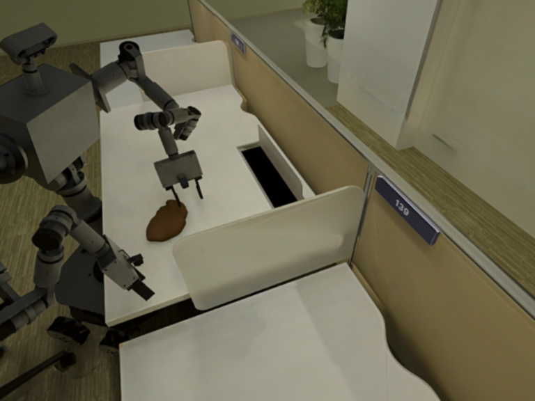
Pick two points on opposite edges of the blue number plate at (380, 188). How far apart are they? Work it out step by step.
Physical size ~ 22.1 cm
Edge pixels: (376, 180), (436, 240)
Size in pixels = sqrt((436 - 376)**2 + (240 - 180)**2) = 85 px
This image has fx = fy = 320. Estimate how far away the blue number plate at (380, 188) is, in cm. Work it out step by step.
Distance = focal length * physical size / size in pixels = 320 * 22.1 / 85 = 83.2 cm
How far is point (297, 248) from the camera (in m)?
1.009
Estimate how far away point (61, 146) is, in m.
1.062
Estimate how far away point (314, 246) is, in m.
1.033
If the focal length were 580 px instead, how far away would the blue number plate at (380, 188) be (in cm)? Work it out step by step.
Distance = focal length * physical size / size in pixels = 580 * 22.1 / 85 = 150.8 cm
